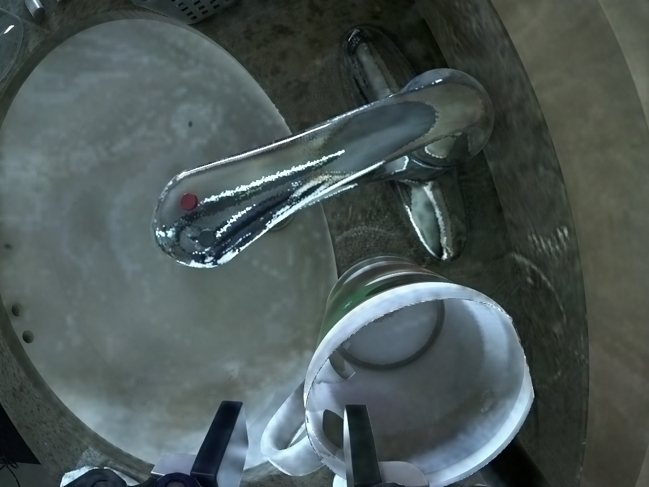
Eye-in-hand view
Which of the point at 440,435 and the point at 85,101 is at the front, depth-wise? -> the point at 440,435
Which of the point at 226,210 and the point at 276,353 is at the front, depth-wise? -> the point at 226,210
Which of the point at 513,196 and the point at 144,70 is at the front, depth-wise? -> the point at 513,196
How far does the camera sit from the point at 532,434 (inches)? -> approx. 9.0 inches
